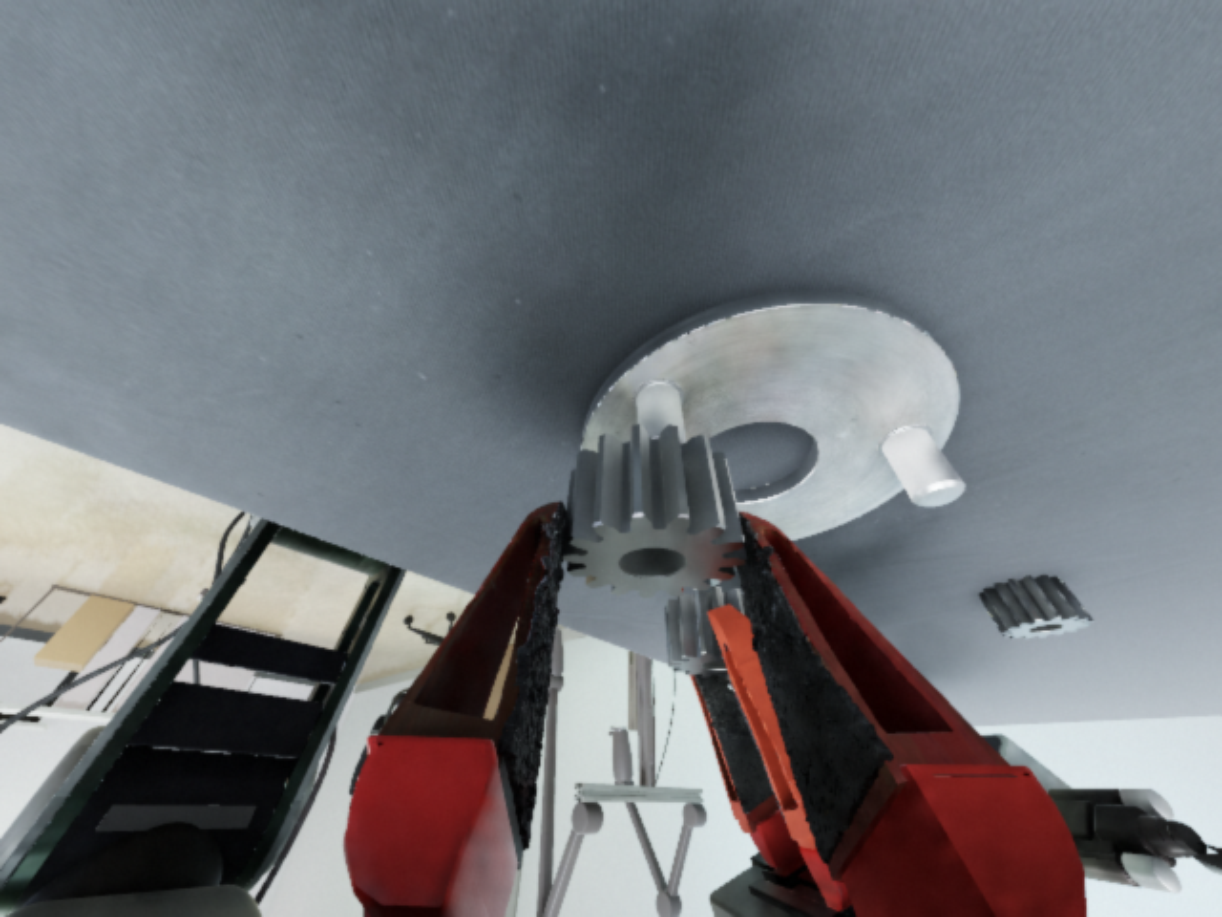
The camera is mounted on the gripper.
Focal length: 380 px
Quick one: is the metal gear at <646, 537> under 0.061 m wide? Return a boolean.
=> true
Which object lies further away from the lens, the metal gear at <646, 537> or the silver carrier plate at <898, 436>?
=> the silver carrier plate
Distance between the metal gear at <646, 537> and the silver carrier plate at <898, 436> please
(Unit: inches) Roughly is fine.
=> 4 in
